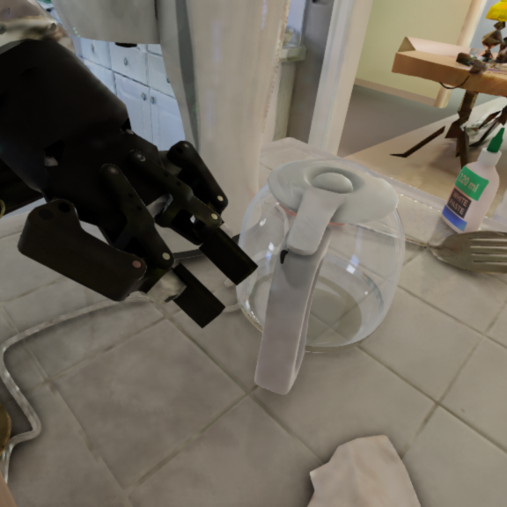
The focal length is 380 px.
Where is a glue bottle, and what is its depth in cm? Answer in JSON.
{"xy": [456, 215], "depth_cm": 53.8}
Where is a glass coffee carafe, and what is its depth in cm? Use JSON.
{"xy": [329, 207], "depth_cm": 27.1}
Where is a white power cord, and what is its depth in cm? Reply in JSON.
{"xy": [4, 460], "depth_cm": 24.7}
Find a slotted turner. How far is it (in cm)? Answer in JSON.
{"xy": [462, 246], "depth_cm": 48.9}
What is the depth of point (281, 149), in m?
0.743
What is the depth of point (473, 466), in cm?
27.7
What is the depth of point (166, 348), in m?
0.337
